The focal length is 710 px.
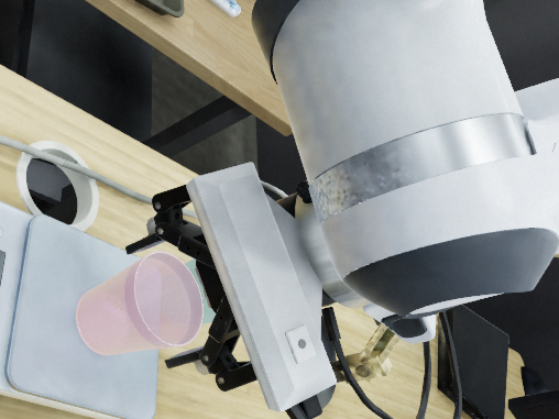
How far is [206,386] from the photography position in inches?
27.56

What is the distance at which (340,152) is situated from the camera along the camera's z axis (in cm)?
30.5

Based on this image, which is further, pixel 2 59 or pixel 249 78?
pixel 2 59

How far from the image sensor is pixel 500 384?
123.6 cm

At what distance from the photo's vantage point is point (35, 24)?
155.6 centimetres

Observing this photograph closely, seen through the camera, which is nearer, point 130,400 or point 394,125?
point 394,125

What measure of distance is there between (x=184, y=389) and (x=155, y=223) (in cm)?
21.9

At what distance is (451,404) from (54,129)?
763 millimetres

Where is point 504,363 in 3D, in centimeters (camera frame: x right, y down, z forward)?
(37.6, 26.2, 128.4)

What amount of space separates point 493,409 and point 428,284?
37.93 inches

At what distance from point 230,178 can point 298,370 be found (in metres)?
0.108

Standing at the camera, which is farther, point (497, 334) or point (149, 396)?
point (497, 334)

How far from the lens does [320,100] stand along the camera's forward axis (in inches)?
12.19

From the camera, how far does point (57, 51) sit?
5.202 feet

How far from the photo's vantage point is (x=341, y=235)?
0.311 metres

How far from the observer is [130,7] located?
960mm

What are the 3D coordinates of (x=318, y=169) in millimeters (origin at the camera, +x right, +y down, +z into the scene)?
(16, -17, 318)
